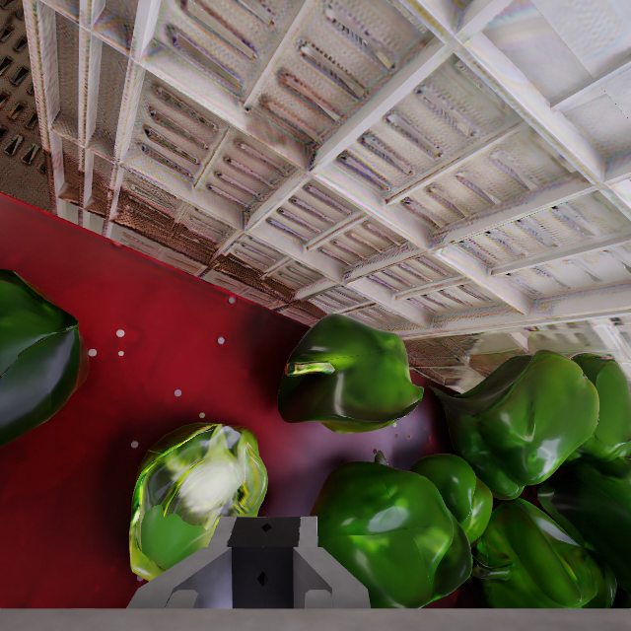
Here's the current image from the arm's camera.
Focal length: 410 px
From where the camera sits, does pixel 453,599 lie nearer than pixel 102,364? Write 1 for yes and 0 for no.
0
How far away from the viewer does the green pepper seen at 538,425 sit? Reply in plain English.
I'd say 27.8 cm.
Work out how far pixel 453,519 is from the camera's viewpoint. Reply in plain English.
Close to 25.4 cm.
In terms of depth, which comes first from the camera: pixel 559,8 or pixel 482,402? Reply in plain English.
Looks like pixel 559,8.
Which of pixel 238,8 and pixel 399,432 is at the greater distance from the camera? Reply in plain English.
Pixel 399,432 lies farther out.
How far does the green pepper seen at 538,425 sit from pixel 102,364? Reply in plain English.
It's about 27.5 cm.
